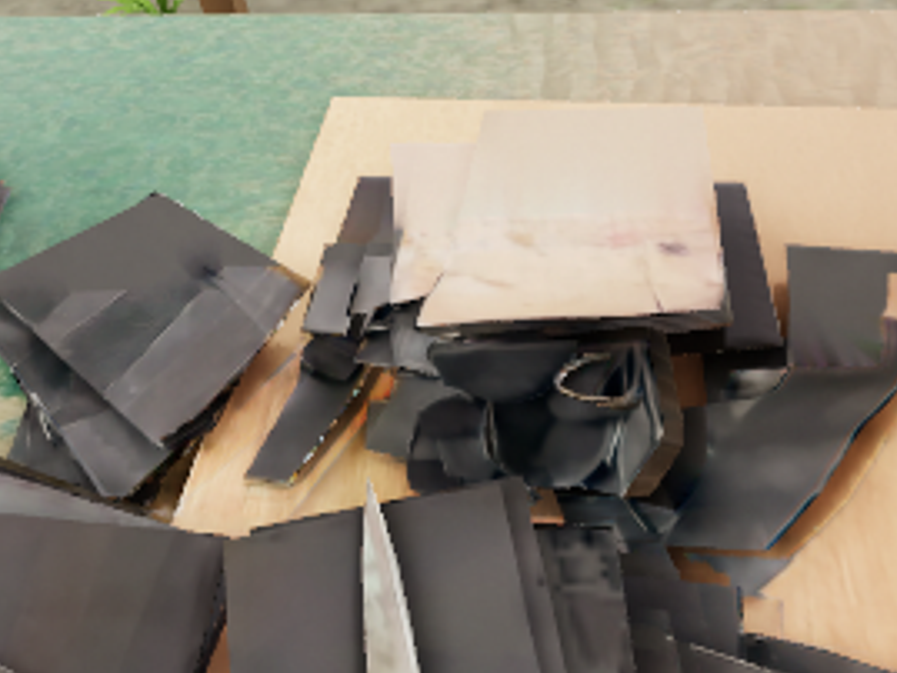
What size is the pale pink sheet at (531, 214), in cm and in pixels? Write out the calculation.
Physical size ≈ 16.2 cm
Edges: (393, 221), (716, 205)
Size in the image = √((716 - 393)² + (221 - 205)²) = 323 px
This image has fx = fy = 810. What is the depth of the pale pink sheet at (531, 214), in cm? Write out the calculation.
Distance from the camera = focal length · physical size / size in the image = 810 · 16.2 / 323 = 40.6 cm
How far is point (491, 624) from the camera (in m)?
0.347
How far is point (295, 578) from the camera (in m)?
0.373
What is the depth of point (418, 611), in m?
0.355
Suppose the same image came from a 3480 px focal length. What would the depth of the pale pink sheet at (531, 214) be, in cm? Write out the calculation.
Distance from the camera = focal length · physical size / size in the image = 3480 · 16.2 / 323 = 174.5 cm
